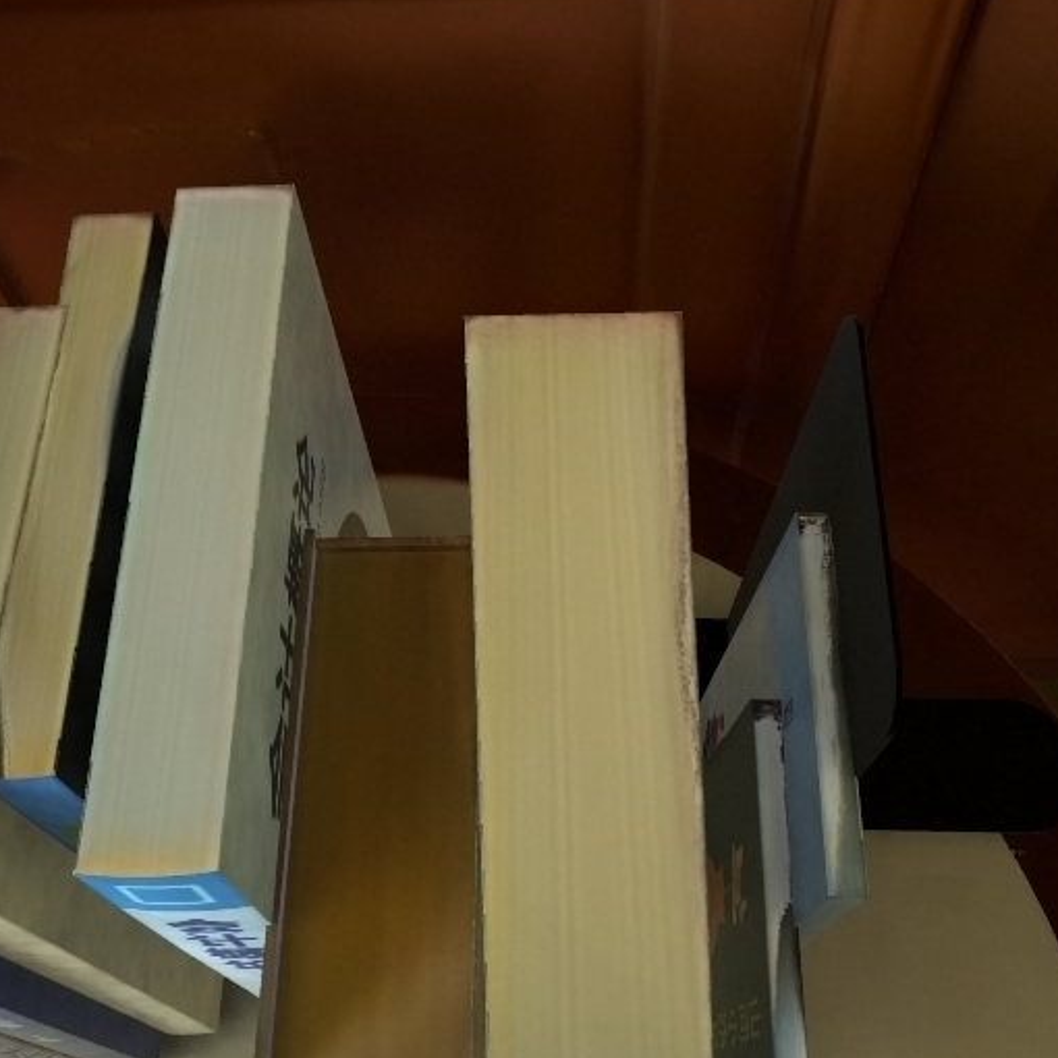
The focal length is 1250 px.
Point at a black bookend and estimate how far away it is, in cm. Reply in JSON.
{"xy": [1013, 758], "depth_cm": 46.9}
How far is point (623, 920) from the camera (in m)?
0.22
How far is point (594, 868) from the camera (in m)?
0.22
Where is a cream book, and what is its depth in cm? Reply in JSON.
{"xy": [13, 888], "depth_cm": 27.2}
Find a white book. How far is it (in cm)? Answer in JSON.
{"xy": [256, 355], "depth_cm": 27.9}
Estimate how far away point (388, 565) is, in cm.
30.1
